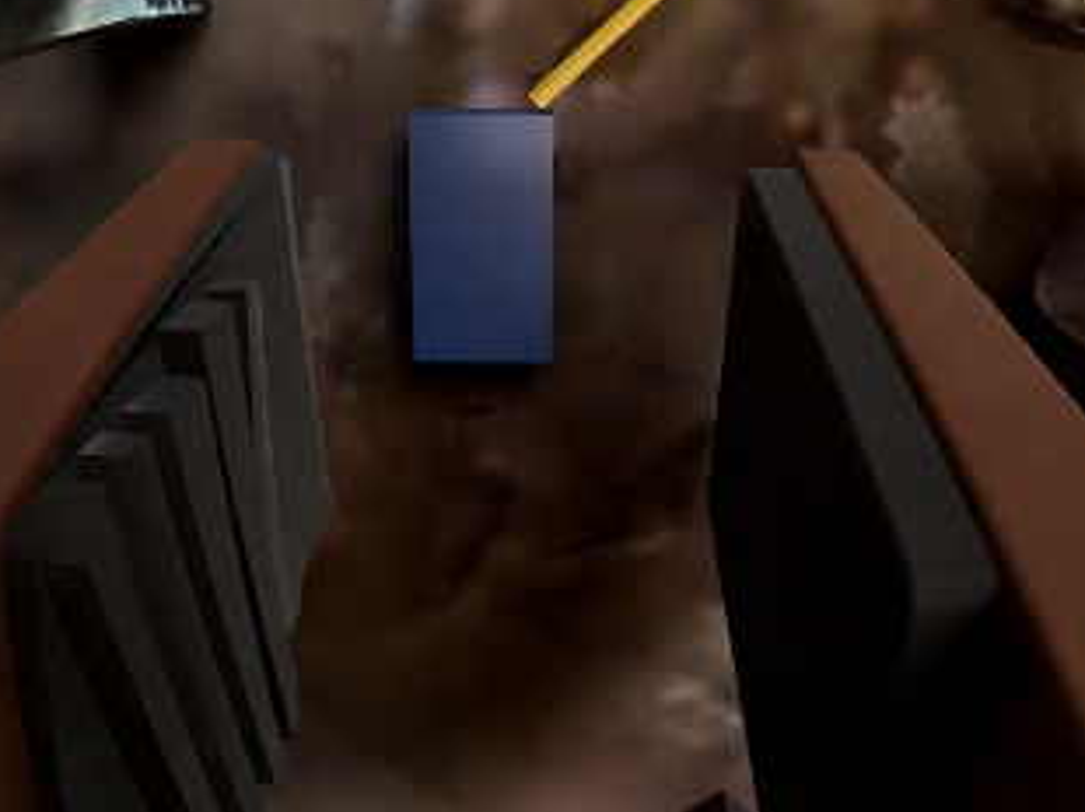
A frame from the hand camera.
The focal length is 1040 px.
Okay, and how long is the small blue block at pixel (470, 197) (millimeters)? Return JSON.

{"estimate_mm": 18}

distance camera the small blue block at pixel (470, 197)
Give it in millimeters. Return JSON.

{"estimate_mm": 72}

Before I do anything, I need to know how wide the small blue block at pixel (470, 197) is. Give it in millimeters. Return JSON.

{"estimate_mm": 10}

